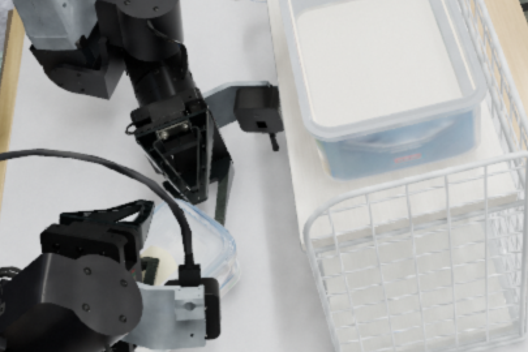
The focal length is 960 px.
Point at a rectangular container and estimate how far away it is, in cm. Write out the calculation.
Pixel: (361, 72)
Edge pixels: (293, 71), (467, 33)
Span in the image = √((467 − 293)² + (71 − 33)²) = 178 px
Physical span ≈ 12.2 cm
Distance from the camera = focal length × physical span ÷ span in the image = 960 × 12.2 ÷ 178 = 65.8 cm
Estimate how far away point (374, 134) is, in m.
0.63
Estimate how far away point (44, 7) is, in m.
0.86
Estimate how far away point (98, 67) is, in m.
0.91
